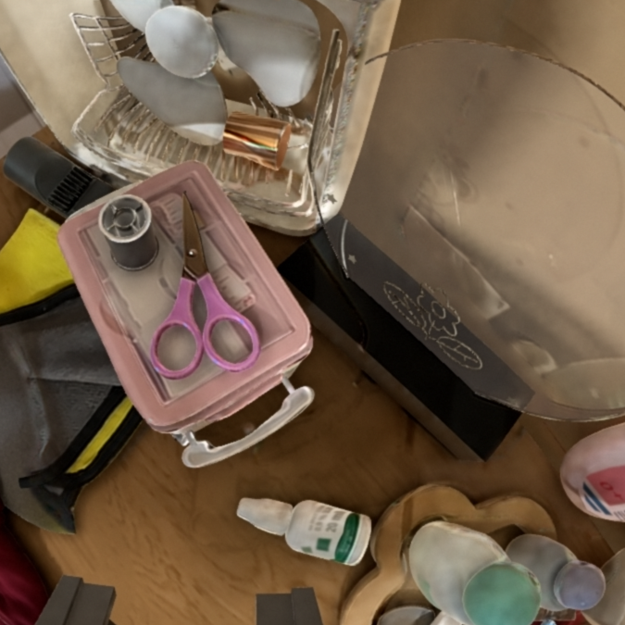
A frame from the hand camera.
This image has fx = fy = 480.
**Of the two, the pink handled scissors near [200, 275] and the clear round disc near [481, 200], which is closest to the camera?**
The clear round disc.

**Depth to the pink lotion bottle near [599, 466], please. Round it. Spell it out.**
Ten inches.

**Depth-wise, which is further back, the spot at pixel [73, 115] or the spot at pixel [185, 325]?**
The spot at pixel [73, 115].

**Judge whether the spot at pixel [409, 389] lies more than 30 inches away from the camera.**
Nope.

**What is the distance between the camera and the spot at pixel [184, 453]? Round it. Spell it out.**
Nine inches.

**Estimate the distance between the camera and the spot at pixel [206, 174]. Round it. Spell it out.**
Ten inches.

